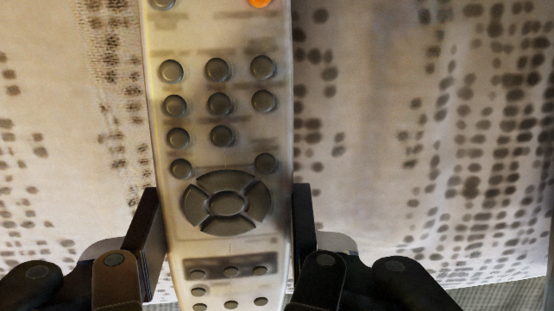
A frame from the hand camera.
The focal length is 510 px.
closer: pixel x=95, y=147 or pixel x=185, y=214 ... pixel x=185, y=214
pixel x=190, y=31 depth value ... 14 centimetres
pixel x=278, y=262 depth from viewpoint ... 18 centimetres
